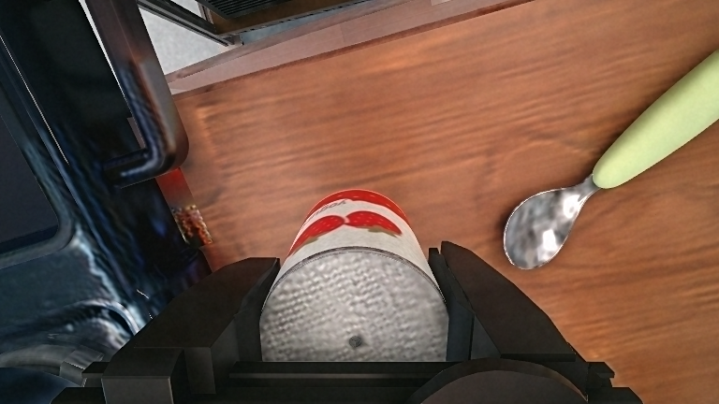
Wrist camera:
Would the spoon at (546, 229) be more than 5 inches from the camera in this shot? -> yes
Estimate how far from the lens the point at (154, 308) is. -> about 5.5 inches
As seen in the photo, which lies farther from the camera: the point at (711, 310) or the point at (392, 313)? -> the point at (711, 310)
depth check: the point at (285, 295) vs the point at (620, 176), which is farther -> the point at (620, 176)
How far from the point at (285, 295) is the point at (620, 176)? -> about 6.1 inches
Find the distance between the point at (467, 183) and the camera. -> about 6.6 inches
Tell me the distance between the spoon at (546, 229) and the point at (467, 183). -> about 1.8 inches
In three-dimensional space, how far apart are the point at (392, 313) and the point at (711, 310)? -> about 8.4 inches
